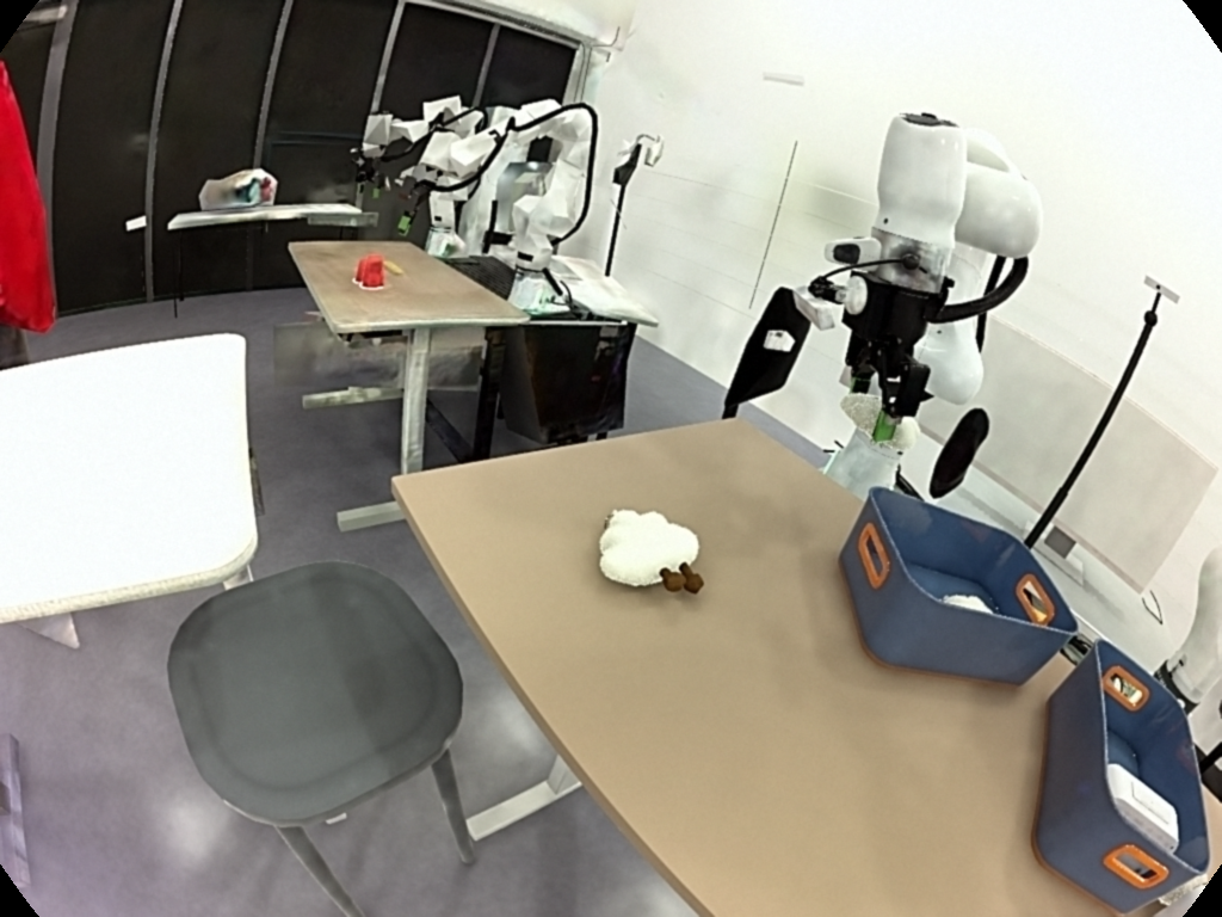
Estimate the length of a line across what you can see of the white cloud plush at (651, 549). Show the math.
Actual size: about 9.3 cm
Endpoints: (600, 542), (696, 556)
Size in pixels = sqrt((696 - 600)^2 + (556 - 542)^2) = 97 px
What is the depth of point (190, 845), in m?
0.571
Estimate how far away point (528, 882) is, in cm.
79.7
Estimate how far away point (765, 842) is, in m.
0.252
